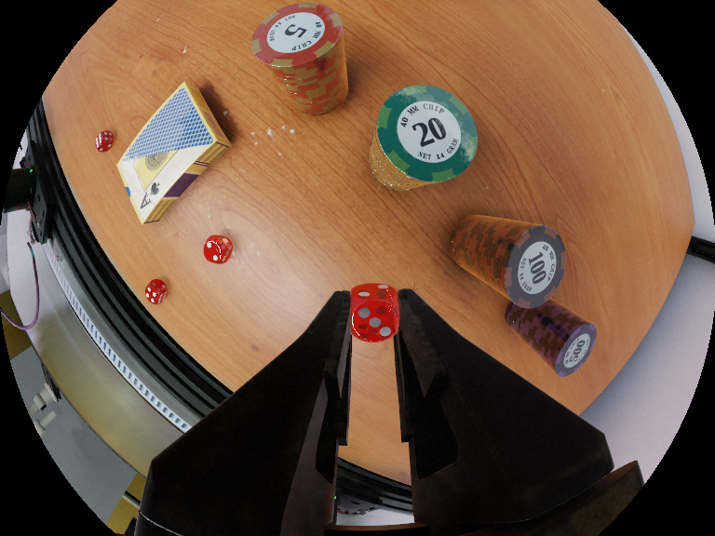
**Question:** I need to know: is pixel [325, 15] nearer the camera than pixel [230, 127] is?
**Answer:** yes

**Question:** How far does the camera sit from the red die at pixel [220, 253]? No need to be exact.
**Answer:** around 15 centimetres

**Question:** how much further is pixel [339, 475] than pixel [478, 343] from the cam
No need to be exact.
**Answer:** around 5 centimetres

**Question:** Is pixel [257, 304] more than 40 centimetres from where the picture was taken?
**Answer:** no

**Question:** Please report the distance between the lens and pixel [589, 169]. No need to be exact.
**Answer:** around 14 centimetres

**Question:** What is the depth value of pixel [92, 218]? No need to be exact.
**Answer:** around 15 centimetres

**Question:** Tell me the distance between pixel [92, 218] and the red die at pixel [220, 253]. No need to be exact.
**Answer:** around 20 centimetres

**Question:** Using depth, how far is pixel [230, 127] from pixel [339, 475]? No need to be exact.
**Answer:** around 38 centimetres

